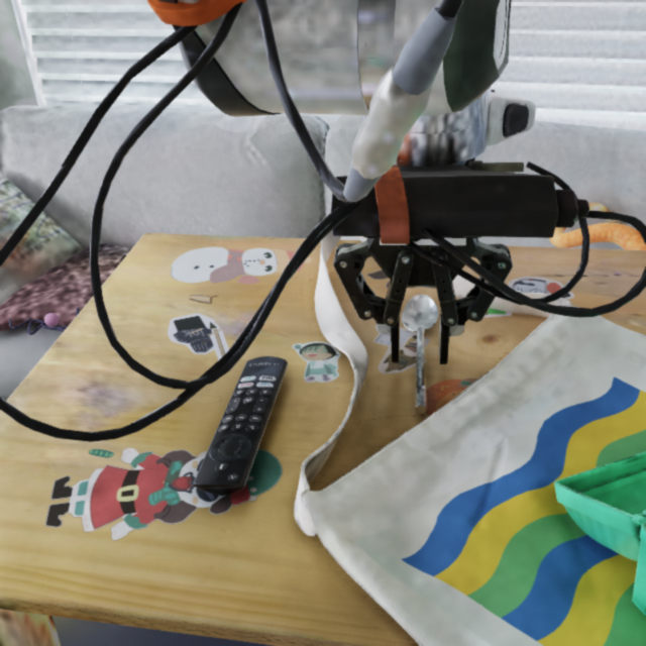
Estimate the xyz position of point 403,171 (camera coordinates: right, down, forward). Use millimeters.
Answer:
(53, -101, 508)

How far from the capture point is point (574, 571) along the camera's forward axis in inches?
18.17

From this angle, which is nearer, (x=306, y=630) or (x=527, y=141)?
(x=306, y=630)

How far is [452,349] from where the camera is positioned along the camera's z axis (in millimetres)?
669

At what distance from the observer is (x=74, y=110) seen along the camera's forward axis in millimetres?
1915

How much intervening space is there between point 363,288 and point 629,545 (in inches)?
11.13

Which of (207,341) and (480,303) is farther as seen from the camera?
(207,341)

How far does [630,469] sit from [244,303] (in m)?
0.39

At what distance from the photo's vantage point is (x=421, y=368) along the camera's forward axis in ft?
2.07

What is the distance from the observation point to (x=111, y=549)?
0.50 m

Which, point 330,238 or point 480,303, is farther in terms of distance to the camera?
point 330,238

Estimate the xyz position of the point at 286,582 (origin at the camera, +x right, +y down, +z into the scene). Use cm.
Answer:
(-2.3, 15.9, 46.9)

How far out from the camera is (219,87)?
1.397 feet

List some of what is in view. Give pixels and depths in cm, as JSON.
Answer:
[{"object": "spoon", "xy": [416, 311], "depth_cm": 71.9}, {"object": "black remote control", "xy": [256, 385], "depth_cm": 61.4}]

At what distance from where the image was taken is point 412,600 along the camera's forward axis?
0.44 m

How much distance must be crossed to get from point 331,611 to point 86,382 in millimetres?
314

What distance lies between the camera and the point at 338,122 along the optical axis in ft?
5.50

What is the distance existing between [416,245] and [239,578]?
0.770ft
